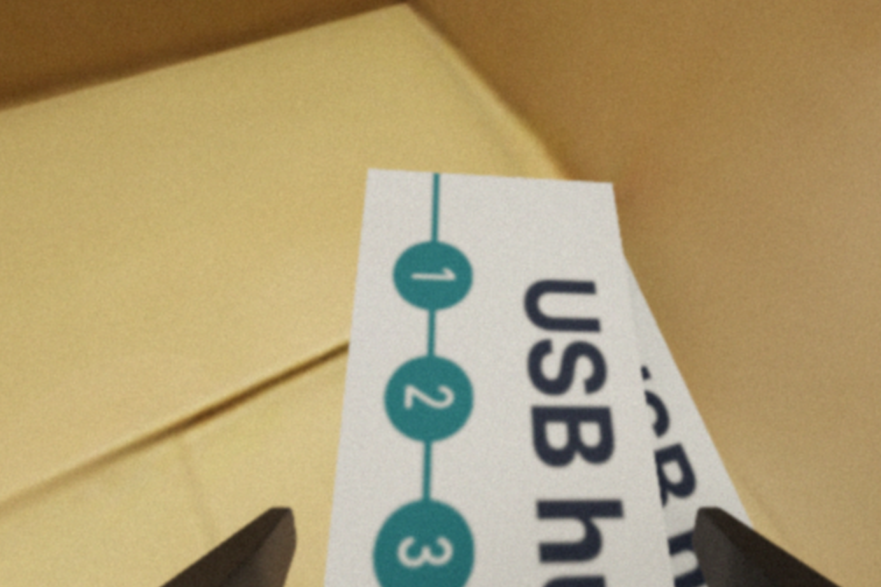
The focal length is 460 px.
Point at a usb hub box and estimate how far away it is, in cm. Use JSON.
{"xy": [493, 552], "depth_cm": 9.1}
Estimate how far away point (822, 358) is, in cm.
10.9
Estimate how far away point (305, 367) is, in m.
0.157
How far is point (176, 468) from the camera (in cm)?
14.1
